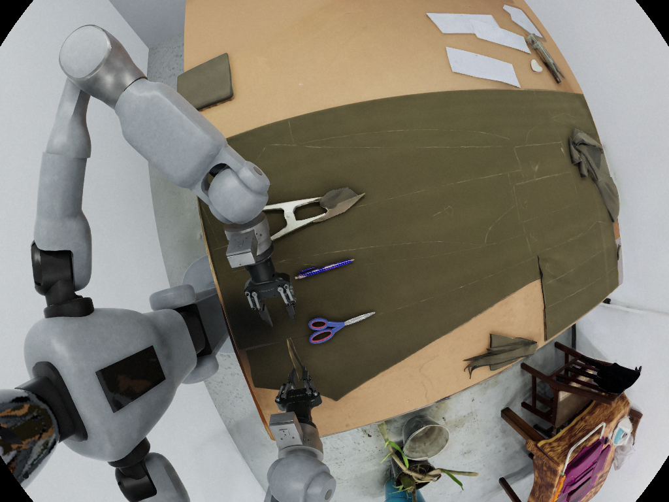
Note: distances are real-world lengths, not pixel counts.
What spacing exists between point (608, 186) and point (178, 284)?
2398mm

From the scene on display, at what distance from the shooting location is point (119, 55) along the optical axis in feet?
0.726

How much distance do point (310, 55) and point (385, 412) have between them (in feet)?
3.602

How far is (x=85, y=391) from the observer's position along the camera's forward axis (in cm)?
23.1

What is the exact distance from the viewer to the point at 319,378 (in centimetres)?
67.2

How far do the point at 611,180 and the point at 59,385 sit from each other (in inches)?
68.17

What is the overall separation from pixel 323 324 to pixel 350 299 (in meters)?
0.094

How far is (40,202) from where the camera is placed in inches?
8.98

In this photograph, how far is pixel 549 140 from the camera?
0.711 meters

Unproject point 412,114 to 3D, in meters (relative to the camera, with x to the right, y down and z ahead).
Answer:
(0.226, -0.394, 0.691)

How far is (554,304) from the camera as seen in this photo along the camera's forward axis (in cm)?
70.2

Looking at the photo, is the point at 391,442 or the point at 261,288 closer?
the point at 261,288

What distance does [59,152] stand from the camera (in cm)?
22.6

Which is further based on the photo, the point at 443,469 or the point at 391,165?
the point at 443,469

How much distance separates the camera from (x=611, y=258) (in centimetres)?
72.1

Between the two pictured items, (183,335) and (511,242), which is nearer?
(183,335)

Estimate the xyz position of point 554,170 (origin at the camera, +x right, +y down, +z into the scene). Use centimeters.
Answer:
(78.4, -28.6, 71.0)
